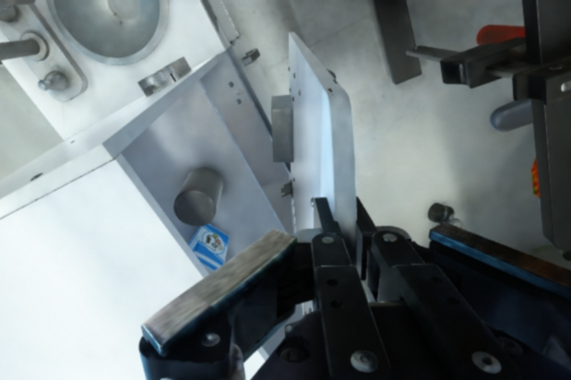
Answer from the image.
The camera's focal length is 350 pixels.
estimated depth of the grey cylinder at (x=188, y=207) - 14 inches
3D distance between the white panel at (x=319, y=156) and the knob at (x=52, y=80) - 18 inches
